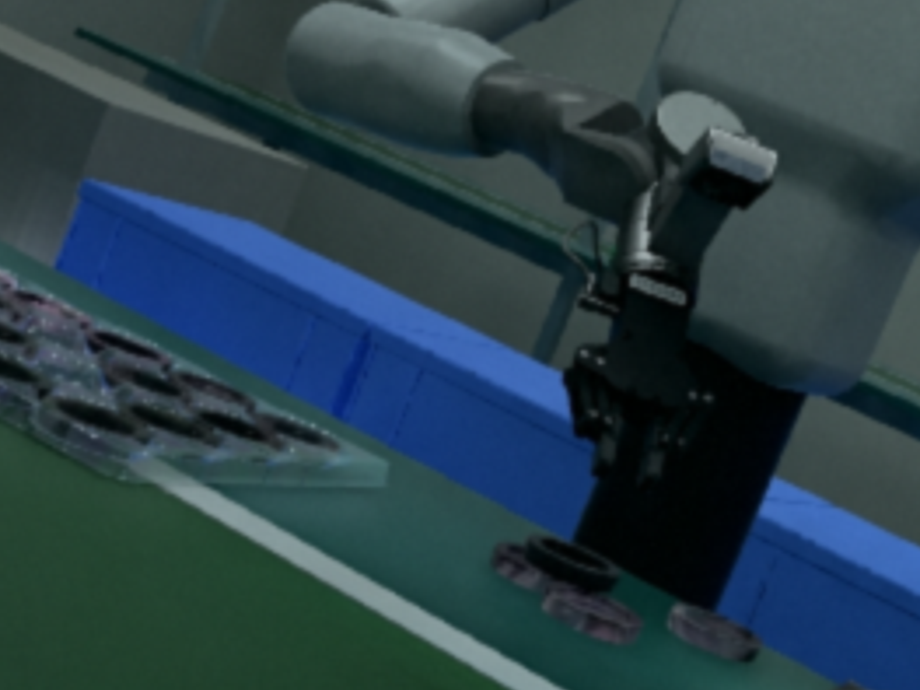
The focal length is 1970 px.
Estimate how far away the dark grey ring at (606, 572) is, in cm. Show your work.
Physical size ≈ 5.6 cm
Edges: (524, 540), (615, 585)
Apparent size = √((615 - 524)² + (585 - 540)²) = 102 px
Distance from the camera = focal length · physical size / apparent size = 1970 · 5.6 / 102 = 108.2 cm
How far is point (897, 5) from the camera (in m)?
1.430
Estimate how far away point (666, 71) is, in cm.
151.1
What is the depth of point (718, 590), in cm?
155.6
